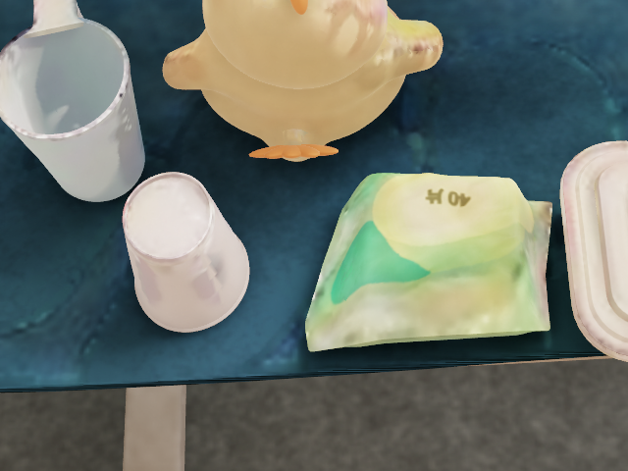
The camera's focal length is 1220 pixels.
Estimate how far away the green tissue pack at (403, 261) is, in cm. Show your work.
True size ≈ 13.2 cm
Edges: (323, 261), (546, 261)
Apparent size = 546 - 323 = 223 px
Depth = focal length · true size / apparent size = 1220 · 13.2 / 223 = 72.2 cm
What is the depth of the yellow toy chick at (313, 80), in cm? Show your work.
True size ≈ 14.4 cm
Edges: (166, 80), (404, 80)
Apparent size = 404 - 166 = 238 px
Depth = focal length · true size / apparent size = 1220 · 14.4 / 238 = 73.8 cm
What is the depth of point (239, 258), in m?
0.728
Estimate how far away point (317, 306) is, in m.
0.717
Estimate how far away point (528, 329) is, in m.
0.693
